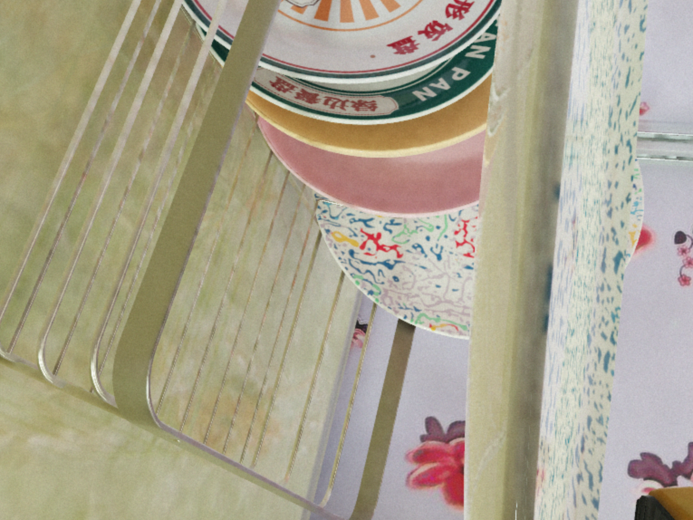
greater camera distance (the silver wire dish rack at (149, 331), pixel (298, 30))	Pixel (298, 30)
the large speckled plate at (548, 419) depth estimate	16.8 cm
viewer distance to pixel (458, 38)	37.7 cm
